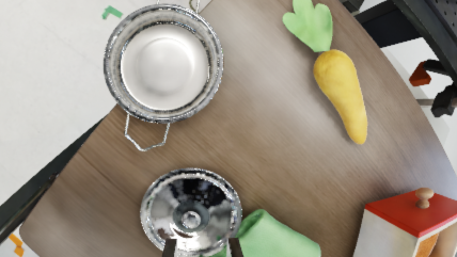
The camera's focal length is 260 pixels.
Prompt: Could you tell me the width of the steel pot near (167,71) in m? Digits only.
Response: 0.098

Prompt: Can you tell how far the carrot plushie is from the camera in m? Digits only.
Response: 0.215

